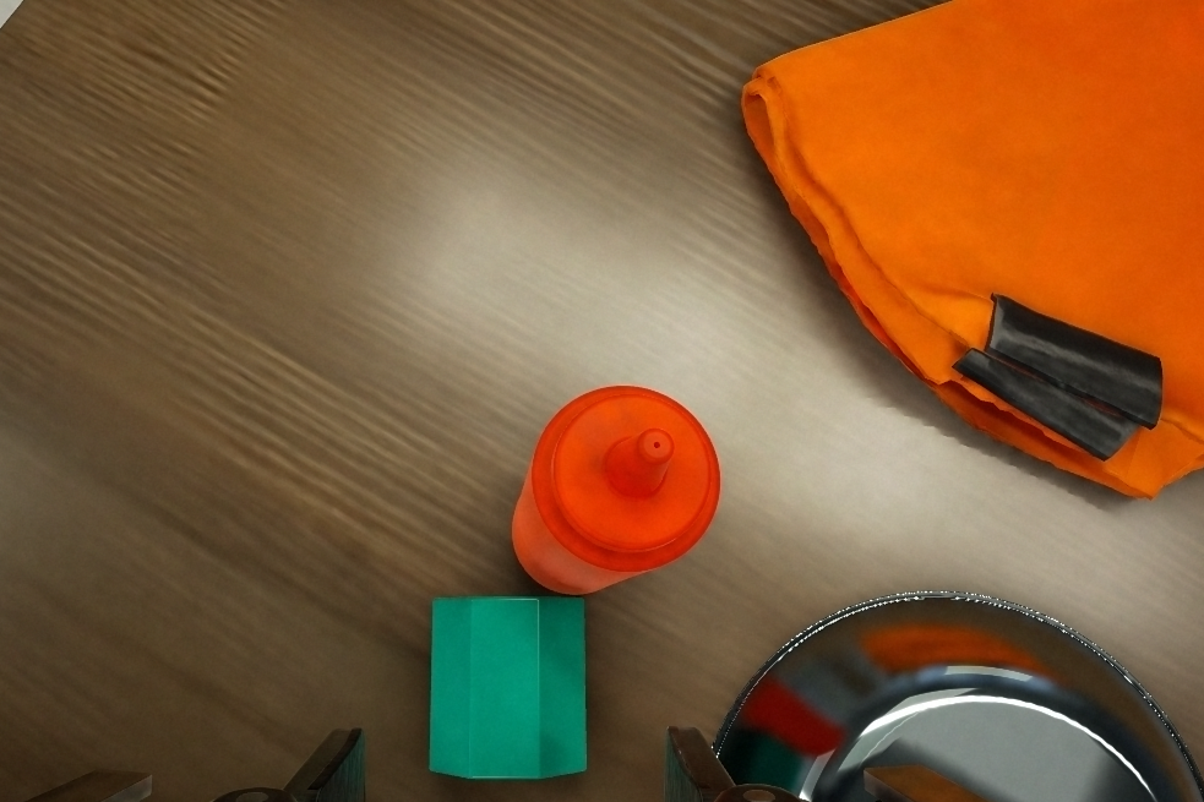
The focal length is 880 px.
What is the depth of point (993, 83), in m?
0.25
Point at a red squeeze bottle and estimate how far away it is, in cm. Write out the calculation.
Position in the image: (644, 508)
Endpoints: (576, 398), (642, 572)
Span in pixels = √((642 − 576)² + (572 − 398)²) = 186 px
Actual span ≈ 3.4 cm
Distance from the camera = focal length × actual span / span in pixels = 880 × 3.4 / 186 = 16.1 cm
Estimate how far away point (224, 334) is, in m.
0.26
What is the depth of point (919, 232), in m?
0.24
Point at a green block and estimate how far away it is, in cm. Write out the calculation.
Position in the image: (504, 667)
Endpoints: (508, 596), (508, 778)
Span in pixels = 778 − 596 = 182 px
Actual span ≈ 4.0 cm
Distance from the camera = focal length × actual span / span in pixels = 880 × 4.0 / 182 = 19.3 cm
